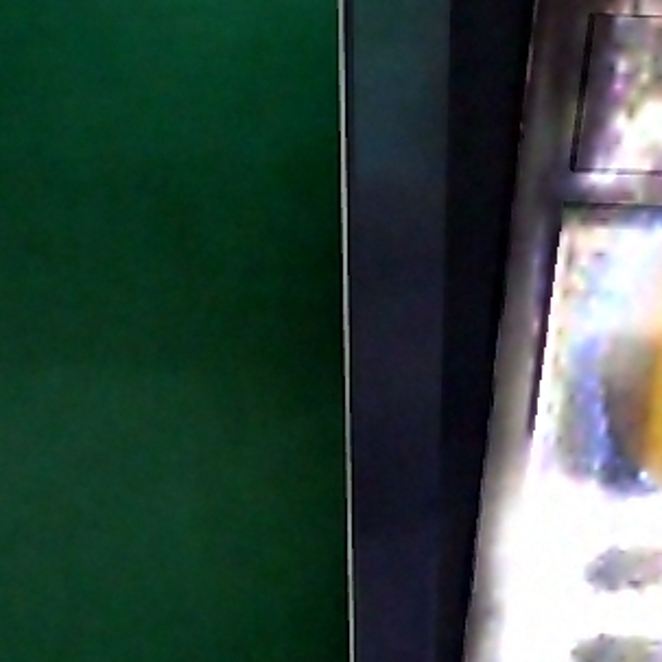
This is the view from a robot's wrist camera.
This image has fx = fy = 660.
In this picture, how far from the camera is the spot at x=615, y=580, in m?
Roughly 0.096 meters from the viewpoint.
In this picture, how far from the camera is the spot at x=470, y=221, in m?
Roughly 0.096 meters from the viewpoint.
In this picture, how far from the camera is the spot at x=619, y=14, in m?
Roughly 0.088 meters from the viewpoint.
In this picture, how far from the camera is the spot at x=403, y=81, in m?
Roughly 0.078 meters from the viewpoint.
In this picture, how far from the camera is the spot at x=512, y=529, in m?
Roughly 0.093 meters from the viewpoint.
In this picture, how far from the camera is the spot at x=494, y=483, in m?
Roughly 0.093 meters from the viewpoint.
